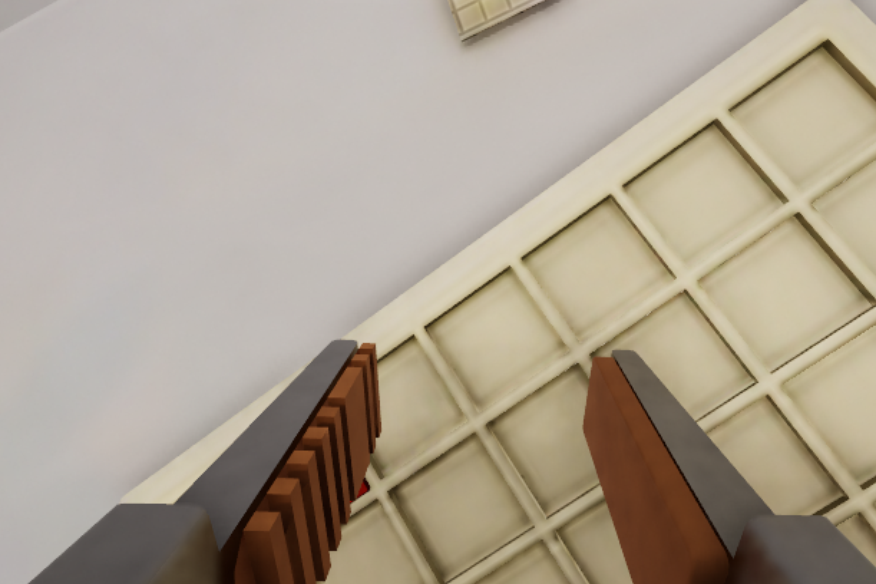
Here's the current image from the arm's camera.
Looking at the gripper, is the surface at 720,300 off to its left or its right? -> right
What about the surface at 870,72, within 60 mm of the jaw tips? Answer yes or no. -> no
you're the gripper. is the surface at 797,294 less than 49 mm from your fingertips? Answer yes or no. -> no
What forward distance along the gripper's axis separates the fingertips from the surface at 720,300 (millimeters)? -> roughly 31 mm
